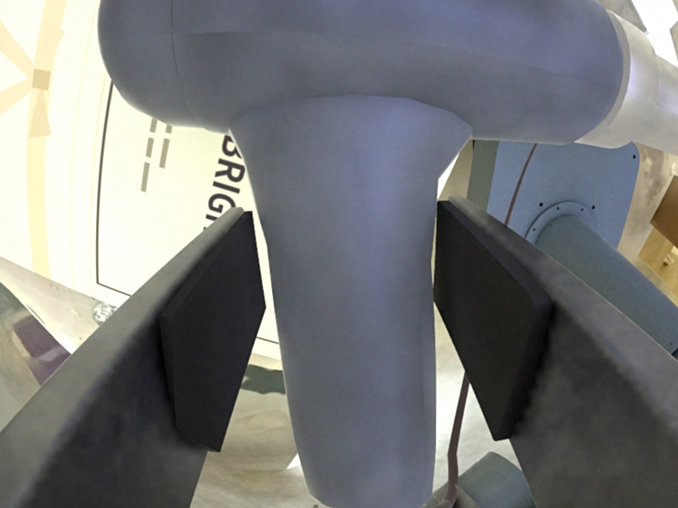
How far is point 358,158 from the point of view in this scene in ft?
0.237

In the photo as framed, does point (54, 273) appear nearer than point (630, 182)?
Yes

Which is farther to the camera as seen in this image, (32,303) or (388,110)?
(32,303)

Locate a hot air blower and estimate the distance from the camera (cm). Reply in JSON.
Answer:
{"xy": [488, 42], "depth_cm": 6.0}

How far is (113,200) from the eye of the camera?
19.2 centimetres

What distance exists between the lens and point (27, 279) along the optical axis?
0.233 metres

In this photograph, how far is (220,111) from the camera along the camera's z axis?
0.073m

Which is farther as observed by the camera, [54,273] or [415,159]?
[54,273]

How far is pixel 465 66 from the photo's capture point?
0.063 metres

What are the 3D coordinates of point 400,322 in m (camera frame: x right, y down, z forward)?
(0.013, 0.014, 0.075)

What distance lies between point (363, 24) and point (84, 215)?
21.9cm

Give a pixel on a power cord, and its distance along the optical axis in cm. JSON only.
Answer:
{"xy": [453, 475], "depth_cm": 17.8}

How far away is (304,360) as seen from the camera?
78 millimetres

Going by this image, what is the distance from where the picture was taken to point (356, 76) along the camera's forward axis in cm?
6.5

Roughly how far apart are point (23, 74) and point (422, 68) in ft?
0.785

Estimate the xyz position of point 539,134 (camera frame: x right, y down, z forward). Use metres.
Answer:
(0.051, -0.030, 0.080)

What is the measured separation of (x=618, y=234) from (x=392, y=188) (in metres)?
1.166

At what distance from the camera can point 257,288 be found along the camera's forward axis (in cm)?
9.1

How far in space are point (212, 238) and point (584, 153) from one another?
0.992 m
